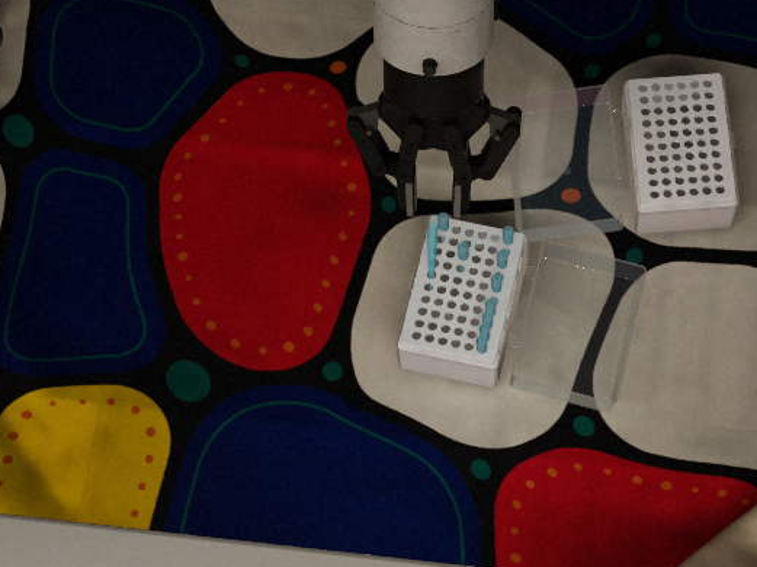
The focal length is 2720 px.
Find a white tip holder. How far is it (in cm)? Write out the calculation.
Location: (664, 144)
Endpoints: (505, 166), (733, 150)
Size in pixels = sqrt((733 - 505)^2 + (166 - 150)^2) = 229 px
Physical size ≈ 18.6 cm
Depth = focal length * physical size / size in pixels = 2720 * 18.6 / 229 = 220.9 cm
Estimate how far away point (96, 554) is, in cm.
104.5
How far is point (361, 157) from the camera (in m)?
2.27
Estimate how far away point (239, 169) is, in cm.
226.7
